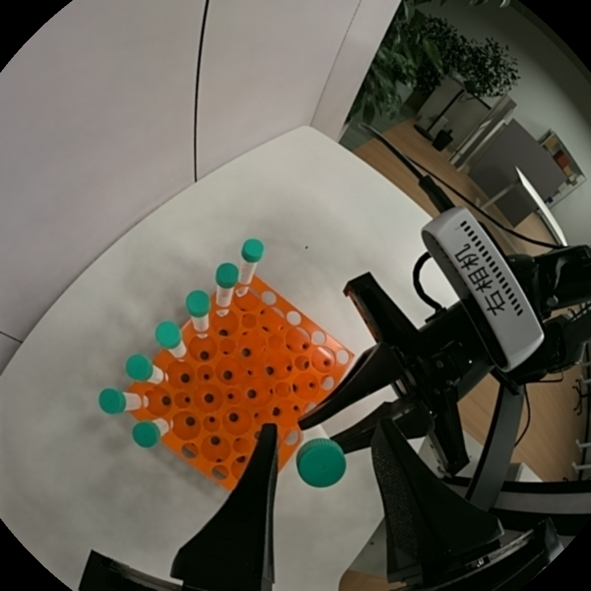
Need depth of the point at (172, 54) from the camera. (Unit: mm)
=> Roughly 170 mm.
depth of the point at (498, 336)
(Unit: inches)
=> That's 3.4 in.
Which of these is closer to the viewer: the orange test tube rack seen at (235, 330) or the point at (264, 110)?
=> The orange test tube rack seen at (235, 330), by the look of it.
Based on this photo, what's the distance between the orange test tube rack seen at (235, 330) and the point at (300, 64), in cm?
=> It's about 50.4 cm.
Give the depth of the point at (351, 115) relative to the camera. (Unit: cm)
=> Estimated at 97.4 cm.
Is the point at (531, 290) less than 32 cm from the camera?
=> yes
